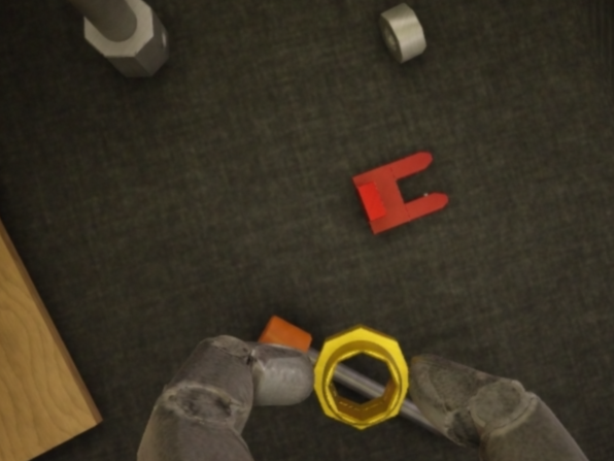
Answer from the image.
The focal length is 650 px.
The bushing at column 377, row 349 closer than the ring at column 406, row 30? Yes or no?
yes
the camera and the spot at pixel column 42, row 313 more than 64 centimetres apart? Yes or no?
no
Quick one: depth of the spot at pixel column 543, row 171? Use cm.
30.2
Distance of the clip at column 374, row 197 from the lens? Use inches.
11.1
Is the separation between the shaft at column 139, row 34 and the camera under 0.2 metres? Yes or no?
no
